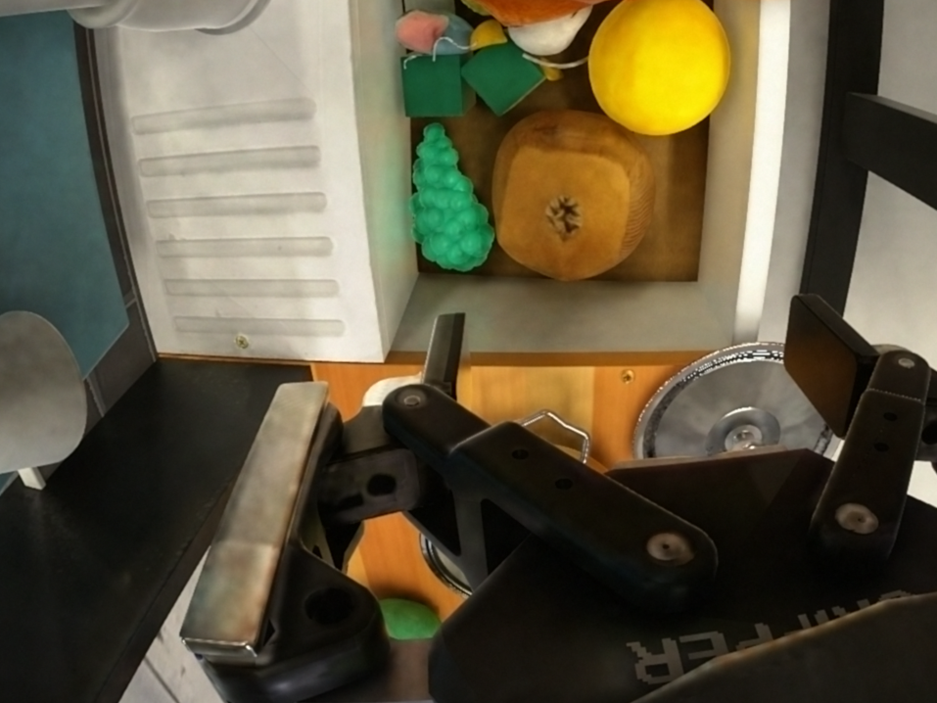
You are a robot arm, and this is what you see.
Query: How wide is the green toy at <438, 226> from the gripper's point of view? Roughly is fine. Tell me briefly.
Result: Somewhere near 3 centimetres.
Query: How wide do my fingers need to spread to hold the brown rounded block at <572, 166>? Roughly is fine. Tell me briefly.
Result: Around 7 centimetres, I'd say.
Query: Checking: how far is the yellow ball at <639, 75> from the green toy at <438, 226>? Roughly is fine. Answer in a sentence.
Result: That's roughly 13 centimetres.
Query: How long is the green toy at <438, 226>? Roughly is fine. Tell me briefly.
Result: Probably 6 centimetres.
